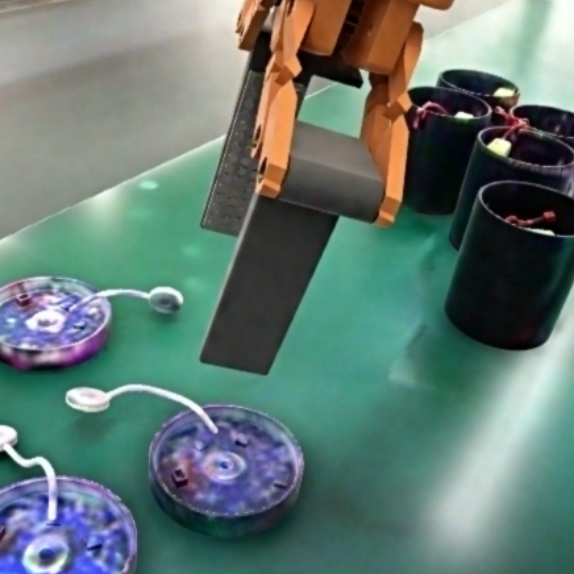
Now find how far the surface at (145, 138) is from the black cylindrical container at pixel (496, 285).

329 mm

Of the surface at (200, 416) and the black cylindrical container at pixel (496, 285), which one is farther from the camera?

the black cylindrical container at pixel (496, 285)

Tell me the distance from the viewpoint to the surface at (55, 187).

501 mm

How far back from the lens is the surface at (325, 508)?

287 mm

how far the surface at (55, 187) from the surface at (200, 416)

263 mm

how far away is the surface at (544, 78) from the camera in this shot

851 mm

